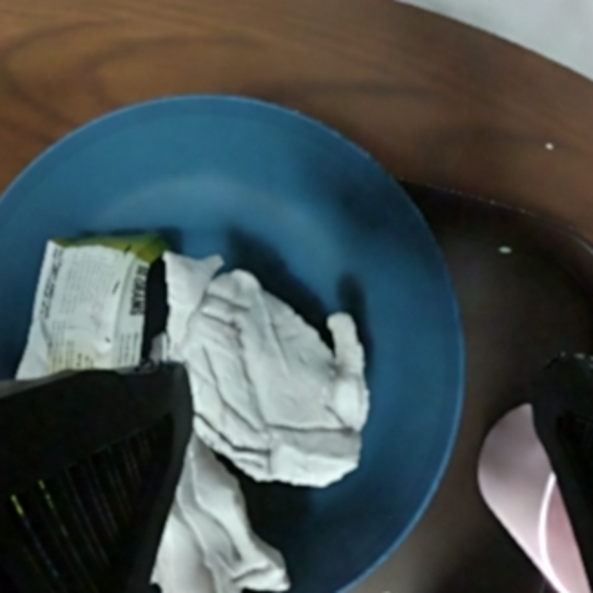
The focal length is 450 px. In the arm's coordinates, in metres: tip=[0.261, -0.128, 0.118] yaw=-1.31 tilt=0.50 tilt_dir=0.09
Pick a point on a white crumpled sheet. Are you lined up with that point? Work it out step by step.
White crumpled sheet: pixel (256, 376)
Going straight down, the gripper lands at: (341, 384)
Error right in the image ≈ -0.030 m
Error up in the image ≈ 0.003 m
Image right, in the arm's axes = (cos(yaw), sin(yaw)) = (cos(-1.31), sin(-1.31)) = (0.258, -0.966)
Image up, in the arm's axes = (-sin(yaw), cos(yaw)) = (0.966, 0.258)
Move = error right × image right + error up × image up = -0.030 × (0.258, -0.966) + 0.003 × (0.966, 0.258) = (-0.005, 0.030) m
Target = tip + move = (0.261, -0.128) + (-0.005, 0.030) = (0.256, -0.098) m
Distance to move = √((-0.005)² + 0.030²) = 0.030 m
Lined up (within 0.02 m)? 0.030 ≥ 0.02, so no
